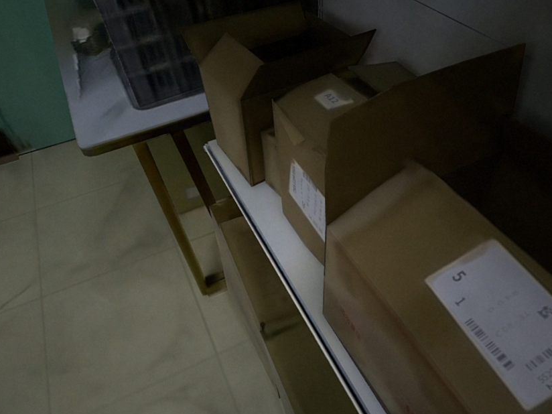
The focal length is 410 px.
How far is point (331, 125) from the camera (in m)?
0.38
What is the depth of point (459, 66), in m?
0.41
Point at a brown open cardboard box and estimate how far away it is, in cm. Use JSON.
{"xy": [258, 69], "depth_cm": 59.9}
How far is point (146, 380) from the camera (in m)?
1.25
